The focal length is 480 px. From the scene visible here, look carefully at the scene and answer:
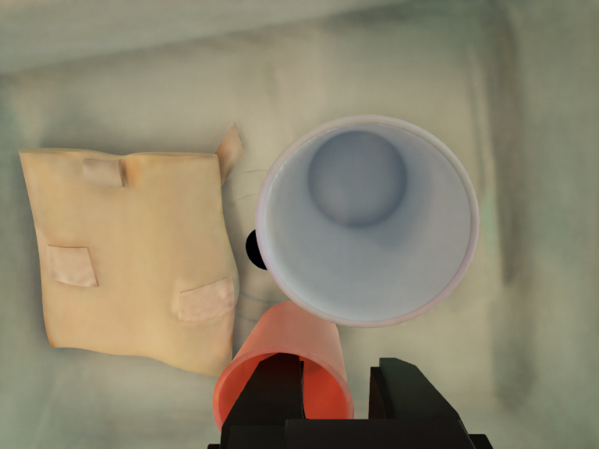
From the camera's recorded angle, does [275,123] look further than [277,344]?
Yes

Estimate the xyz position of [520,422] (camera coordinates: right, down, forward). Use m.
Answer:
(0.082, 0.073, 0.178)

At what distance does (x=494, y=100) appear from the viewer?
6.42 inches

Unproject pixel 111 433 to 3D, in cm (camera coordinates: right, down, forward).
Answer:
(-8.2, 9.1, 21.0)

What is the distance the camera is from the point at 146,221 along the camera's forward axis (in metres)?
0.17

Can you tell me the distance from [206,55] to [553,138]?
115 millimetres

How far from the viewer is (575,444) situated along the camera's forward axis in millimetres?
154

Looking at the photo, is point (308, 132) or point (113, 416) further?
point (113, 416)

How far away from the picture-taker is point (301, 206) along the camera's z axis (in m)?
0.16

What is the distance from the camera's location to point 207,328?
177 millimetres

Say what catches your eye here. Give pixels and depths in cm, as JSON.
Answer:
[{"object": "flat beige square", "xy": [137, 284], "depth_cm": 17.5}, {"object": "light blue cup", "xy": [345, 199], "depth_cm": 17.4}]

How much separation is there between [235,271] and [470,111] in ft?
0.33

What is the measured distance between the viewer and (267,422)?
0.12 meters

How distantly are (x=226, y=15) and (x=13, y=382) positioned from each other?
152 millimetres

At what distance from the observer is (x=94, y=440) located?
0.21 m

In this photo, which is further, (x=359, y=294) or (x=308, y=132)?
(x=359, y=294)

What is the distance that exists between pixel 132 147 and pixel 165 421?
117 millimetres

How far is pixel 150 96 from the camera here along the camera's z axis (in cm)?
17.4
